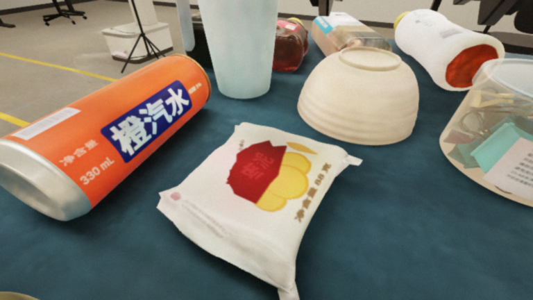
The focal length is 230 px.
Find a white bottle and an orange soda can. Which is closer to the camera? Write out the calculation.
White bottle: at (457, 53), depth ≈ 25.3 cm
Orange soda can: at (62, 155), depth ≈ 11.4 cm
Compare the depths: 11.4 < 25.3
Closer: orange soda can
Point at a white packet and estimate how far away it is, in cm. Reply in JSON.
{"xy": [261, 230], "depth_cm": 10.5}
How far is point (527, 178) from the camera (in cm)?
14.3
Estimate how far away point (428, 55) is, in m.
0.293
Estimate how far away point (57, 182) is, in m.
0.111
